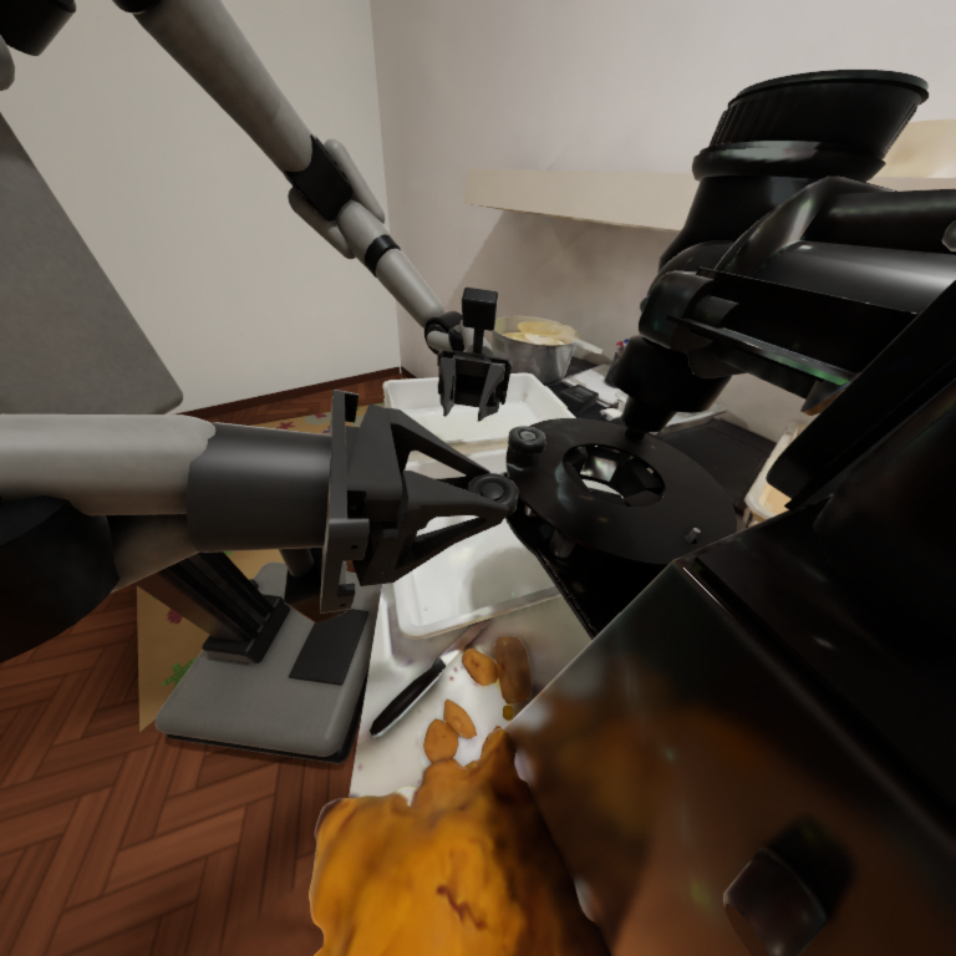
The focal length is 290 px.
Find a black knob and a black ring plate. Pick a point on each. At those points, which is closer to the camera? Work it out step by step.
Black knob: pixel (523, 435), depth: about 26.6 cm
Black ring plate: pixel (670, 528), depth: about 22.7 cm
Comparison: 22.7 < 26.6
Answer: black ring plate
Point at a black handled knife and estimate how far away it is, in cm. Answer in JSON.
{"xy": [422, 681], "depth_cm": 36.8}
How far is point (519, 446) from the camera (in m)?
0.258
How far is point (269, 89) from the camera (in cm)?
35.0
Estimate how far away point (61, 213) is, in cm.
28.1
